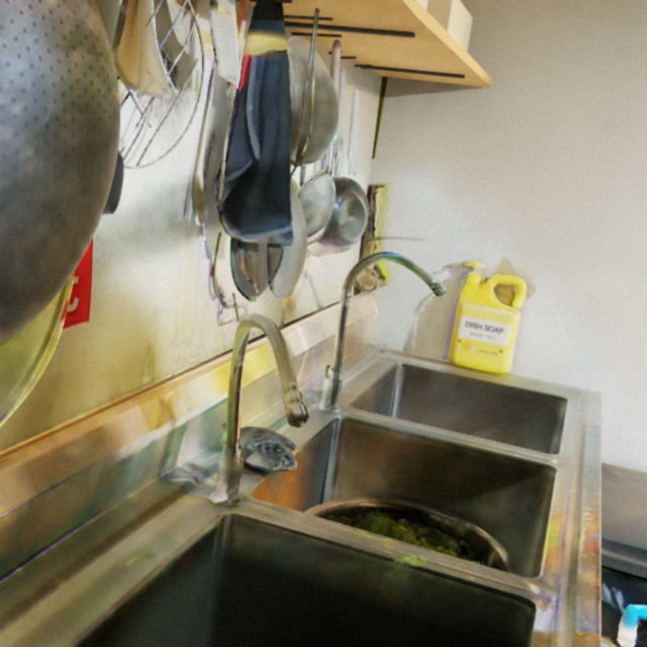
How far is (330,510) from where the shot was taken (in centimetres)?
132.3

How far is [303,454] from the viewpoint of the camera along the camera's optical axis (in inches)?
49.59

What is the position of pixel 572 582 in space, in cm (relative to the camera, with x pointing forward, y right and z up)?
(91.5, 29.9, -31.1)

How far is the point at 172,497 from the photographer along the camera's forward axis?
1.01 metres

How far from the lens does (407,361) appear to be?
6.046ft

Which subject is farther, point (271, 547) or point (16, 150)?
point (271, 547)

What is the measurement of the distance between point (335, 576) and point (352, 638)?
8.5 centimetres

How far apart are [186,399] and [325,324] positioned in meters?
0.56

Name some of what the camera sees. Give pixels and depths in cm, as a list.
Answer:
- yellow soap jug (482, 326): 180.6 cm
- scourer (263, 442): 114.5 cm
- dark blue cloth (263, 75): 103.1 cm
- sink tap spout (301, 413): 77.2 cm

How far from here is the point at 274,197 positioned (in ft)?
3.53

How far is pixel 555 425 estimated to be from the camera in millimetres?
1716

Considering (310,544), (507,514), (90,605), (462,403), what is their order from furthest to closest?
(462,403) → (507,514) → (310,544) → (90,605)

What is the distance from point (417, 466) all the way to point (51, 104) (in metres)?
0.99

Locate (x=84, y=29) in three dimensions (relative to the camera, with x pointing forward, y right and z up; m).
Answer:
(0.584, -0.183, 0.225)

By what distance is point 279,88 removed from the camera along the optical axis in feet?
3.42

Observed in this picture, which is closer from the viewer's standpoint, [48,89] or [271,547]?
[48,89]

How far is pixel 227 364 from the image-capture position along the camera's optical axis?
119.5cm

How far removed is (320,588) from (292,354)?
0.52 meters
